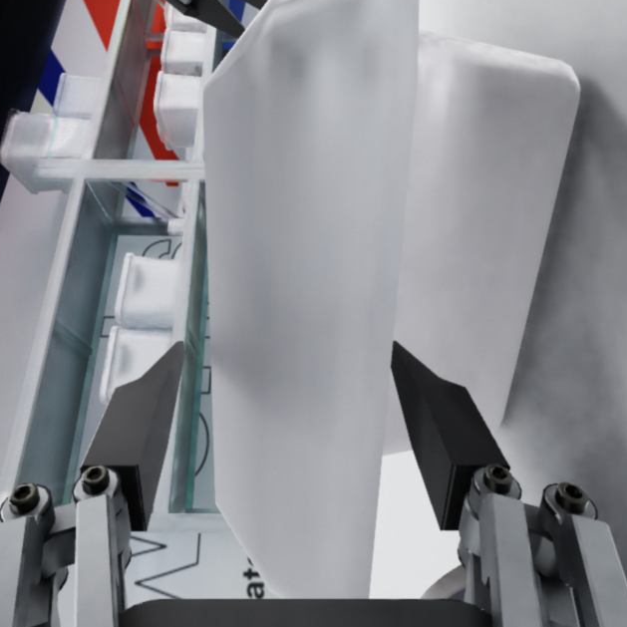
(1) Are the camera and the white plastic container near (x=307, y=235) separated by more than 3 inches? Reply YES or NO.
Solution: YES.
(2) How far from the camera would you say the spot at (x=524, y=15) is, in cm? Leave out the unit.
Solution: 21.2
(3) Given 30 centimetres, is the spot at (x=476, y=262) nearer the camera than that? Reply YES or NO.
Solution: YES.
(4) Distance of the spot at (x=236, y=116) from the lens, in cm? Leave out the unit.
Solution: 11.5
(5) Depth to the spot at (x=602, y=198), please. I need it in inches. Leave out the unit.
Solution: 6.9
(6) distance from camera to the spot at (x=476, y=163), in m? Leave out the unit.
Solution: 0.176
